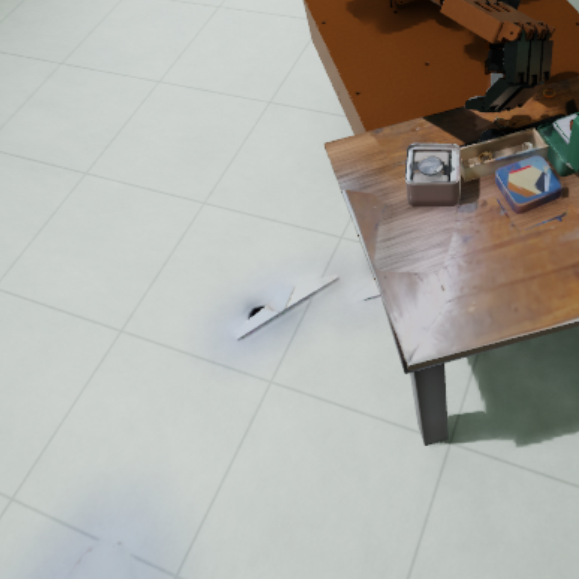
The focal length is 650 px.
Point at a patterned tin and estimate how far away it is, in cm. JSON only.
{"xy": [521, 190], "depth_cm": 108.9}
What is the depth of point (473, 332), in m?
0.970
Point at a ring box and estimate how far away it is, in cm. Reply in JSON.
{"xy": [513, 142], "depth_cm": 116.5}
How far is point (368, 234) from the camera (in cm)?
110.4
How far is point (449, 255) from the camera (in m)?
1.058
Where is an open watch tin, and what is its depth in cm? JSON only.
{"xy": [452, 193], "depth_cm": 108.6}
